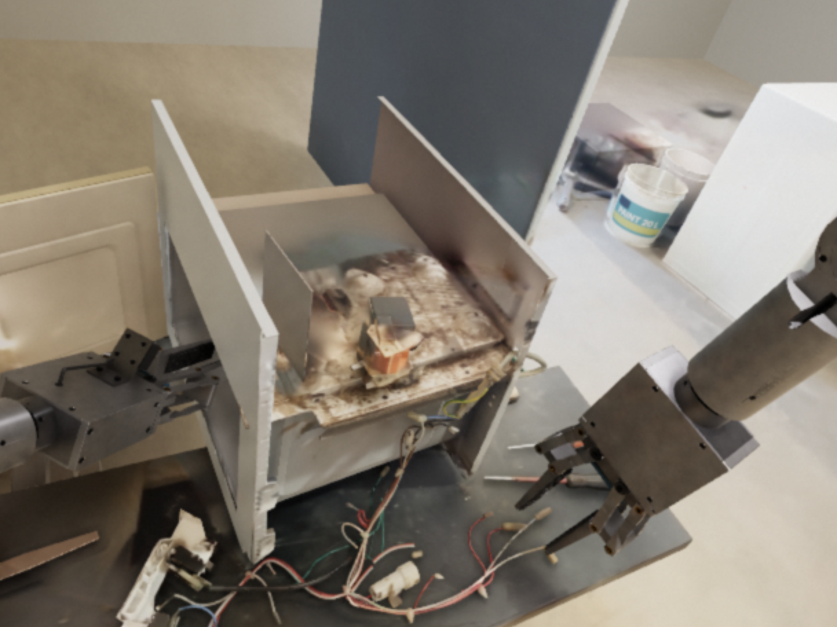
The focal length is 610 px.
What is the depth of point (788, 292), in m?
0.312
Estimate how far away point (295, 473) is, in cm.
57.4
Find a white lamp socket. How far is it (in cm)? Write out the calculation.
Position in the image: (394, 586)
Endpoints: (375, 602), (418, 572)
Apparent size = sqrt((418 - 375)**2 + (602 - 572)**2) = 52 px
Actual size ~ 4.8 cm
Distance = focal length * actual size / apparent size = 610 * 4.8 / 52 = 56.3 cm
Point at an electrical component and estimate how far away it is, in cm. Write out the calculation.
Position in the image: (383, 323)
Endpoints: (377, 387), (401, 297)
Apparent size = sqrt((401 - 377)**2 + (387 - 297)**2) = 93 px
Actual size ~ 7.8 cm
Distance = focal length * actual size / apparent size = 610 * 7.8 / 93 = 51.2 cm
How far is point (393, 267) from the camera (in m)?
0.653
